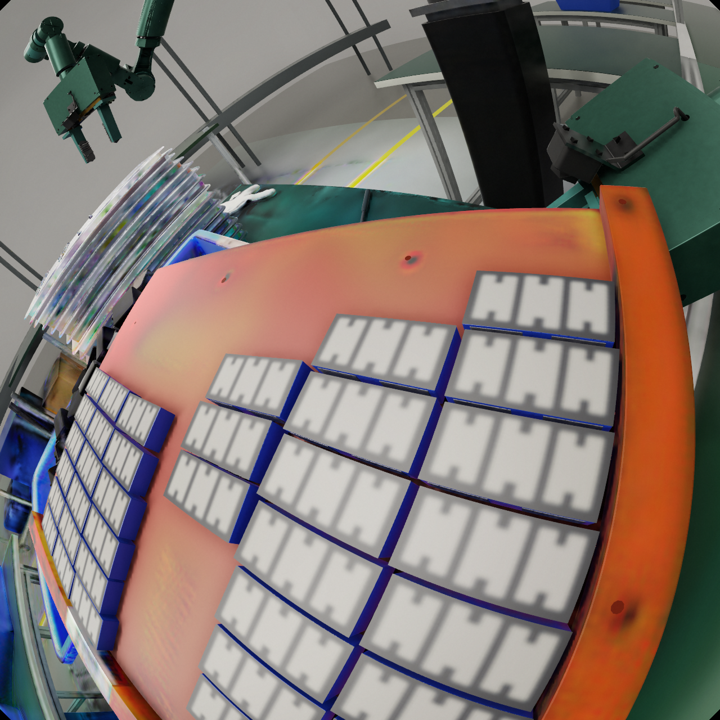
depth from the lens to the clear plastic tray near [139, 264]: 43.2 centimetres
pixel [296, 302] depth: 14.6 centimetres
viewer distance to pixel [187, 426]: 13.9 centimetres
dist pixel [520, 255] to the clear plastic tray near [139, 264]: 51.6 centimetres
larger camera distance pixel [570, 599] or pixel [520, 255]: pixel [520, 255]
